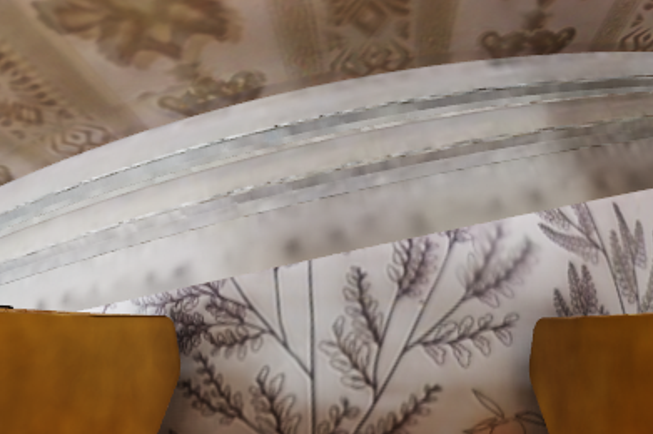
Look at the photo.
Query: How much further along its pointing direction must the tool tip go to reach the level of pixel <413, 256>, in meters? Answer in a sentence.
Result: The along-axis distance from the fingertips to pixel <413, 256> works out to 0.014m.
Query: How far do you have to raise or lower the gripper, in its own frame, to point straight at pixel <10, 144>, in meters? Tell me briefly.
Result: It's 0.055m up in the gripper's frame.
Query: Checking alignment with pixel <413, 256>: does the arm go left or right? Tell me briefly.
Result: Relative to my fingers, pixel <413, 256> is on my right.
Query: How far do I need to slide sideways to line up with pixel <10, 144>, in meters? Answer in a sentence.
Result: The side offset from the fingertips to pixel <10, 144> works out to 0.160m to the left.
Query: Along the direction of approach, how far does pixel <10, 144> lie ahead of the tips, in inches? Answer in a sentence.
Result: Counting only the direction the gripper points, pixel <10, 144> is ahead of the jaw tips by 3.0in.
